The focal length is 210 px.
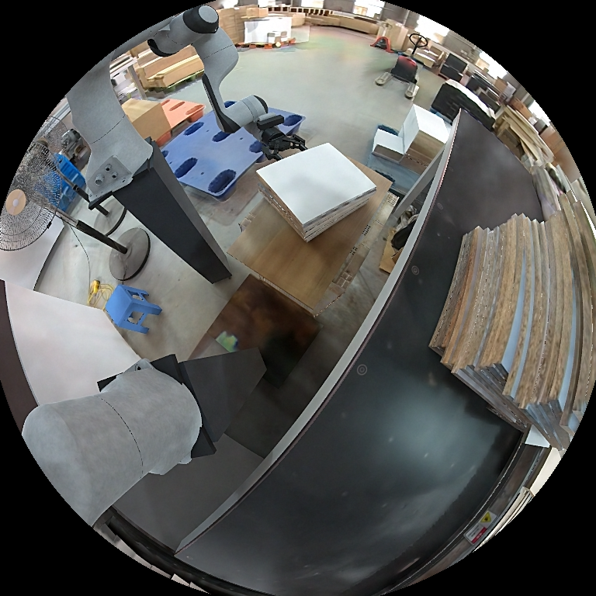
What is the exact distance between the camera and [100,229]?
4.108 feet

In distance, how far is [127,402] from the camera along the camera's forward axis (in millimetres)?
161

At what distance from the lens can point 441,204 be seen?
1.244ft

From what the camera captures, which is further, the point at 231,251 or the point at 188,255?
the point at 188,255

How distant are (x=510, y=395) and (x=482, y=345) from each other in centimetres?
8.3

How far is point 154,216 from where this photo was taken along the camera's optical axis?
1.725ft

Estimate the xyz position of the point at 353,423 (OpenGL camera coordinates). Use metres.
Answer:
(0.086, -0.194, -0.282)

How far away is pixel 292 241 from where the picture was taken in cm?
62.1

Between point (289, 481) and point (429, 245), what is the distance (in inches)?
19.39

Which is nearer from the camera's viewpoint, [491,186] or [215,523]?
[215,523]

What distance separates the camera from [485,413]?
28.9 cm

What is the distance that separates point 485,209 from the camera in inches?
15.62

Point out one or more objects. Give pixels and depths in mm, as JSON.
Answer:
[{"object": "wooden board", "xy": [280, 242], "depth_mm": 618}, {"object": "standing floor fan", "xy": [123, 249], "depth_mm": 1156}, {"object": "particleboard panel", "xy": [504, 316], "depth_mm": 168}]

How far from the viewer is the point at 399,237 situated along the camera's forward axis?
120.6 centimetres

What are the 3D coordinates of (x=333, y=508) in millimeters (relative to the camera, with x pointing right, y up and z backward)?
(63, -378, -244)

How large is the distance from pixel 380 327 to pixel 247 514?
41.5 cm

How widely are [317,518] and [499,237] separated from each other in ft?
1.97

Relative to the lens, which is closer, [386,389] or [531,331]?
[531,331]
